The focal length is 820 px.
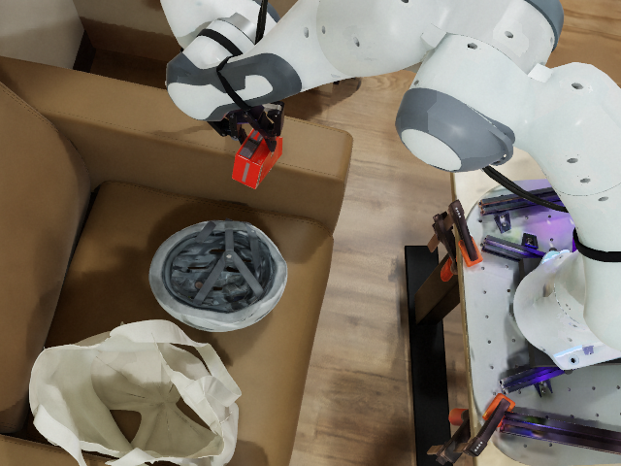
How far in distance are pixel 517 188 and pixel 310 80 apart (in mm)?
292

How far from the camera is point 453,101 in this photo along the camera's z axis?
2.514ft

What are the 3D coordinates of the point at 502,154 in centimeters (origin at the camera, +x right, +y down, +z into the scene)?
(18.8, -7.7, 79.8)

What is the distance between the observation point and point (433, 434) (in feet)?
6.40

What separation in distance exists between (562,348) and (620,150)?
1.639ft

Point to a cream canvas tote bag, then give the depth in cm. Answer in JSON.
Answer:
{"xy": [71, 407], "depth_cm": 135.9}

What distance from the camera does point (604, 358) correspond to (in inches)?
49.10

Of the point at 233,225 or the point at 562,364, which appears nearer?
the point at 562,364

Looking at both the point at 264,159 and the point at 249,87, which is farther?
the point at 264,159

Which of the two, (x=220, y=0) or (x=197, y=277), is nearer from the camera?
(x=220, y=0)

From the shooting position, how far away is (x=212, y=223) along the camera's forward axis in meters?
1.54

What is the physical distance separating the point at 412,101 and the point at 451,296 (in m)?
0.98

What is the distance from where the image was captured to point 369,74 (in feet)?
2.85

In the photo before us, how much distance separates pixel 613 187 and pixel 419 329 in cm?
125.5

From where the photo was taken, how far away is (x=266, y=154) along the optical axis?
1.34 m

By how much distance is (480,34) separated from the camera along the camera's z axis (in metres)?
0.78

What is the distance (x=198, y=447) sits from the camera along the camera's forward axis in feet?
4.98

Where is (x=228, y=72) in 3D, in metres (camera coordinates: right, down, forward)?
(-0.097, -0.190, 0.964)
